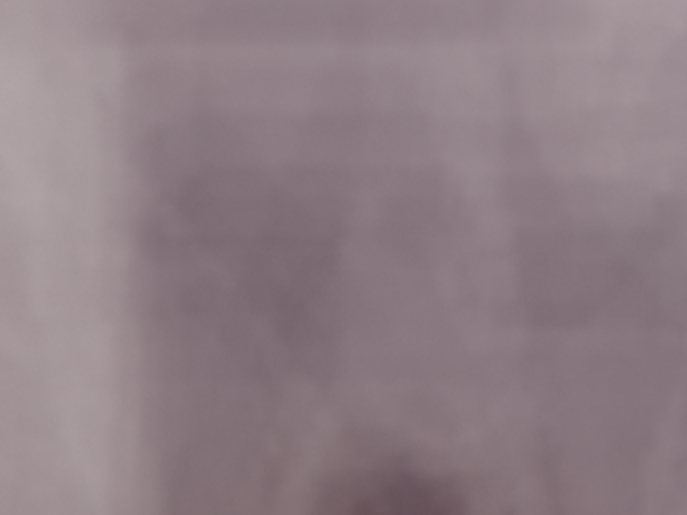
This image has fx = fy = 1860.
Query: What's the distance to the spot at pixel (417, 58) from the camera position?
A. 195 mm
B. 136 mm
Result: B
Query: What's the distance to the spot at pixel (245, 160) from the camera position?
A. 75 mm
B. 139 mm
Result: B
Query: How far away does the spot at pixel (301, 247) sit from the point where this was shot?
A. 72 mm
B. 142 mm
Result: B
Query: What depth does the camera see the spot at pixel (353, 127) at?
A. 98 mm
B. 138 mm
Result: B
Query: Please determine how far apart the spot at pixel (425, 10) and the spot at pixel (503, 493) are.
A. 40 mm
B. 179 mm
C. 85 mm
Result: A
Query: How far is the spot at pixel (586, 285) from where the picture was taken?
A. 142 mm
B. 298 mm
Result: A
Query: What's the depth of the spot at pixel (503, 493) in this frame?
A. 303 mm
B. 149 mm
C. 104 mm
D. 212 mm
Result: B
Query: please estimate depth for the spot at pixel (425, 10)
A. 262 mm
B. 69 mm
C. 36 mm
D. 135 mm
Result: D
